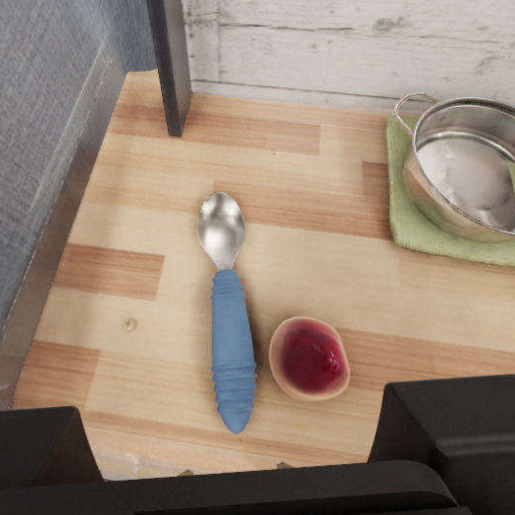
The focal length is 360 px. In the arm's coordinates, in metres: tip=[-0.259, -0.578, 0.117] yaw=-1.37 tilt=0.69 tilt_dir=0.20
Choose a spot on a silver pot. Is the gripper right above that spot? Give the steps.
Silver pot: at (473, 183)
Where the gripper would land: (233, 452)
Offset right in the image ~ 0.174 m
Offset up in the image ~ 0.143 m
Image right, in the arm's axes = (cos(yaw), sin(yaw)) = (cos(-1.37), sin(-1.37)) = (0.199, -0.980)
Image up, in the arm's axes = (-sin(yaw), cos(yaw)) = (0.980, 0.199)
Move = offset right * image right + offset up * image up = 0.174 * (0.199, -0.980) + 0.143 * (0.980, 0.199) = (0.175, -0.142) m
Target = tip + move = (-0.259, -0.578) + (0.175, -0.142) = (-0.084, -0.720) m
Distance to move = sqrt(0.175**2 + (-0.142)**2) = 0.225 m
Lined up (within 0.02 m)? 0.225 >= 0.02, so no
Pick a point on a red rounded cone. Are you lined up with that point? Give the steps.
Red rounded cone: at (307, 349)
Where the gripper would land: (233, 452)
Offset right in the image ~ 0.037 m
Offset up in the image ~ 0.043 m
Image right, in the arm's axes = (cos(yaw), sin(yaw)) = (cos(-1.37), sin(-1.37)) = (0.199, -0.980)
Image up, in the arm's axes = (-sin(yaw), cos(yaw)) = (0.980, 0.199)
Move = offset right * image right + offset up * image up = 0.037 * (0.199, -0.980) + 0.043 * (0.980, 0.199) = (0.050, -0.028) m
Target = tip + move = (-0.259, -0.578) + (0.050, -0.028) = (-0.209, -0.606) m
Distance to move = sqrt(0.050**2 + (-0.028)**2) = 0.057 m
Lined up (within 0.02 m)? 0.057 >= 0.02, so no
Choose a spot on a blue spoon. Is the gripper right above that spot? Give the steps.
Blue spoon: at (230, 301)
Where the gripper would land: (233, 452)
Offset right in the image ~ 0.004 m
Offset up in the image ~ 0.073 m
Image right, in the arm's axes = (cos(yaw), sin(yaw)) = (cos(-1.37), sin(-1.37)) = (0.199, -0.980)
Image up, in the arm's axes = (-sin(yaw), cos(yaw)) = (0.980, 0.199)
Move = offset right * image right + offset up * image up = 0.004 * (0.199, -0.980) + 0.073 * (0.980, 0.199) = (0.072, 0.011) m
Target = tip + move = (-0.259, -0.578) + (0.072, 0.011) = (-0.187, -0.567) m
Distance to move = sqrt(0.072**2 + 0.011**2) = 0.073 m
Lined up (within 0.02 m)? 0.073 >= 0.02, so no
